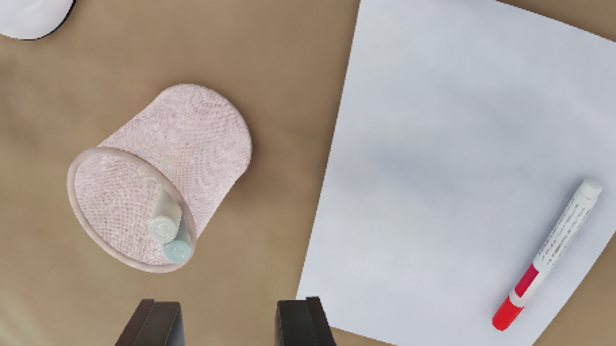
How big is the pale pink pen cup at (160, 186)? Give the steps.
True size ≈ 12.8 cm
Opposite edges: (92, 239), (245, 123)
Apparent size = √((245 − 92)² + (239 − 123)²) = 192 px
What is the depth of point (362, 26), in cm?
25.5
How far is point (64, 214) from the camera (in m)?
0.45
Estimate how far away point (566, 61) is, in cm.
22.1
